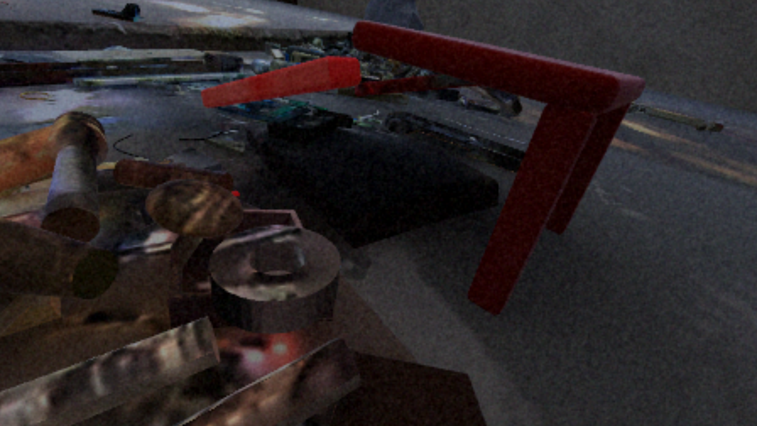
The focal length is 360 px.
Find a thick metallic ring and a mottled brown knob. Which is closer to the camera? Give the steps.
Thick metallic ring: at (293, 308), depth ≈ 13.1 cm
Mottled brown knob: at (218, 215), depth ≈ 18.0 cm
Comparison: 13.1 < 18.0
Closer: thick metallic ring
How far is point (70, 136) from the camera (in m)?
0.209
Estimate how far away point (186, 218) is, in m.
0.171
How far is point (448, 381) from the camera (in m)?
0.147
